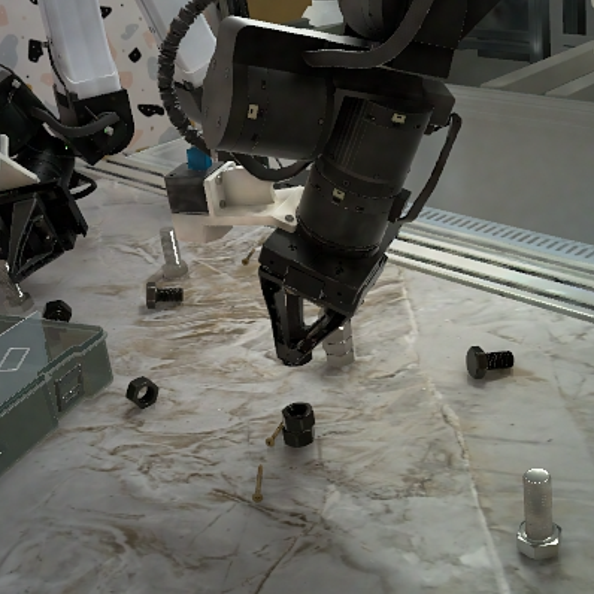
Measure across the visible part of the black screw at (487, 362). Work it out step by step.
True size ≈ 3.7 cm
Edges: (466, 362), (514, 362)
Apparent size = 514 - 466 = 48 px
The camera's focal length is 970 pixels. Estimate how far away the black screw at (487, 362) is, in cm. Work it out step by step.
Distance from the camera = focal length · true size / apparent size = 970 · 3.7 / 48 = 74.8 cm
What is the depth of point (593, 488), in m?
0.604
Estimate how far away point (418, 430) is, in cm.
67.9
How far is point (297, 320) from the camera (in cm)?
66.5
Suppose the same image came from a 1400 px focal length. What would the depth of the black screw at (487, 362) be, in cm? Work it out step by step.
Distance from the camera = focal length · true size / apparent size = 1400 · 3.7 / 48 = 107.9 cm
